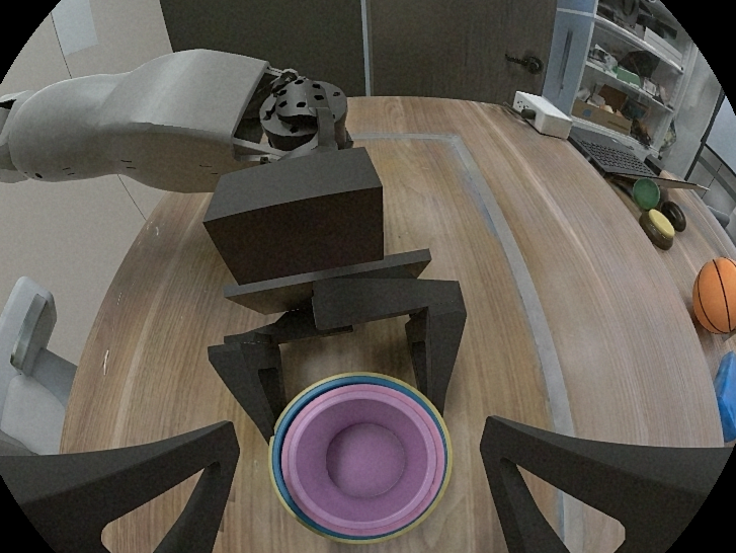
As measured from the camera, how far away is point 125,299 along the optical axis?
0.228m

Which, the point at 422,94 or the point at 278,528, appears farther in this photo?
the point at 422,94

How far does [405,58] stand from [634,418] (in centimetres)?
168.1

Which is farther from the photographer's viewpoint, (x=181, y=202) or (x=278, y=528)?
(x=181, y=202)

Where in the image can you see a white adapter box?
(545, 121)

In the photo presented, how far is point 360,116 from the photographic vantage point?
45.0cm

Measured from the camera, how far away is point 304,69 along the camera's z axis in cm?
132.7

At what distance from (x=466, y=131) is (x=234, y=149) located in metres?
0.395

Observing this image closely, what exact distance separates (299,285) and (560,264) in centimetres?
25.0

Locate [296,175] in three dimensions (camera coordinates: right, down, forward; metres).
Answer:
(-0.018, -0.025, 0.065)

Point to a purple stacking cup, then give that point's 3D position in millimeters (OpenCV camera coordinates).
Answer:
[341, 463], at (-14, 105, 134)

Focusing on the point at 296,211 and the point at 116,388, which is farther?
the point at 116,388

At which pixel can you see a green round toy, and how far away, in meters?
(646, 190), 0.342 meters

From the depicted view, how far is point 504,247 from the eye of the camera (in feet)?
0.827

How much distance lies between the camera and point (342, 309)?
0.125 meters

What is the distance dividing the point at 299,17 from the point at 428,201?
160.5cm

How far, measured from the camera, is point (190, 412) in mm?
165

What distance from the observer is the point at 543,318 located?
204 mm

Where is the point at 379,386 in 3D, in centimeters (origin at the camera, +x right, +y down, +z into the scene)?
(0.5, 5.1, 12.5)

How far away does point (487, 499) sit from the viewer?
5.04 inches
